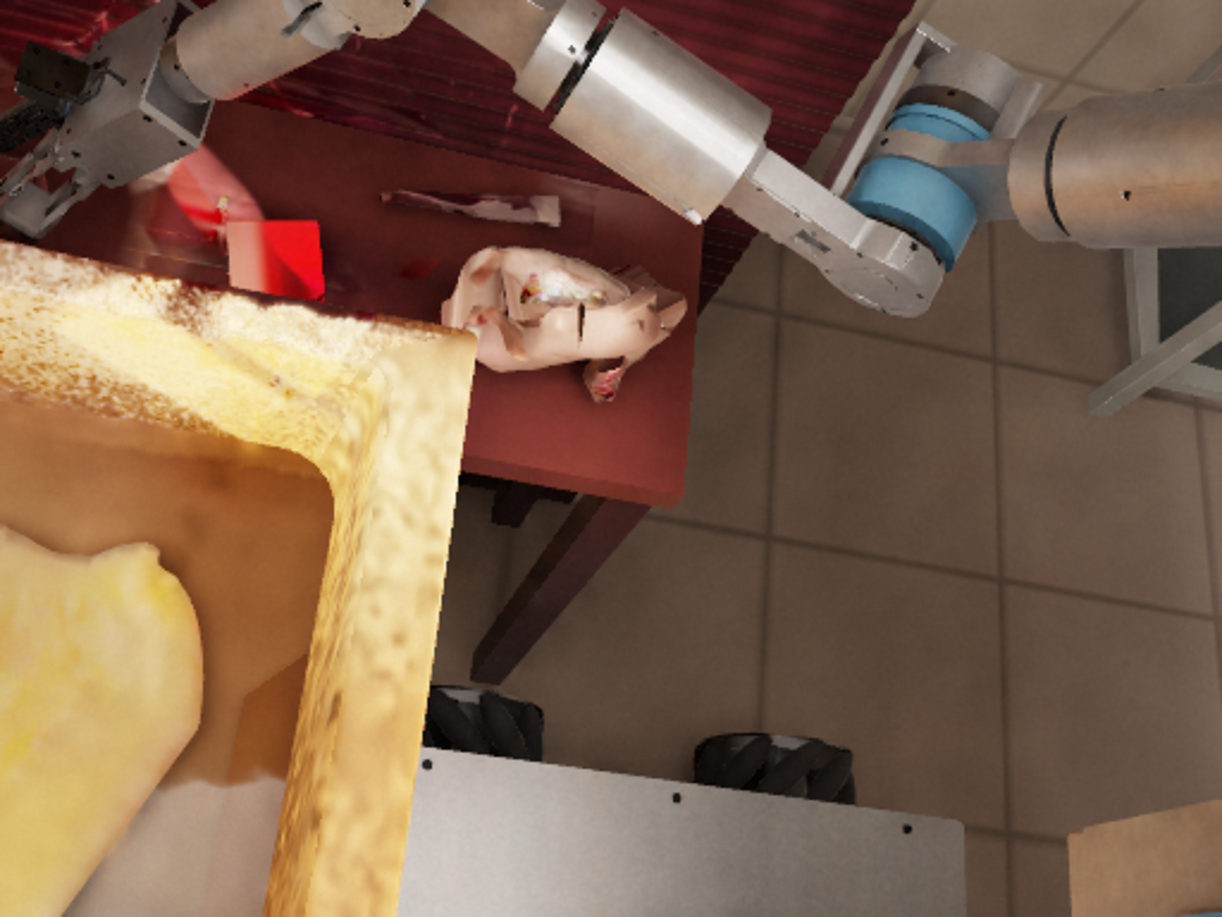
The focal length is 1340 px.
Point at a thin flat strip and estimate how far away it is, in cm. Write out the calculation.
Position in the image: (519, 204)
Opposite edges: (405, 204), (557, 211)
Size in the image = √((557 − 405)² + (211 − 204)²) = 152 px
Real size ≈ 11.2 cm
Distance = focal length × real size ÷ size in the image = 1340 × 11.2 ÷ 152 = 98.7 cm
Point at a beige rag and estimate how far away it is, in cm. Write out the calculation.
Position in the image: (578, 309)
Opposite edges: (458, 283), (655, 345)
Size in the image = √((655 − 458)² + (345 − 283)²) = 207 px
Real size ≈ 14.0 cm
Distance = focal length × real size ÷ size in the image = 1340 × 14.0 ÷ 207 = 90.6 cm
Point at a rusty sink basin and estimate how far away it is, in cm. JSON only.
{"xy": [399, 466], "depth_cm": 71.4}
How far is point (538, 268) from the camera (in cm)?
89.6
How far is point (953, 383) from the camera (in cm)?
187.7
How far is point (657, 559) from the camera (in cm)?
166.1
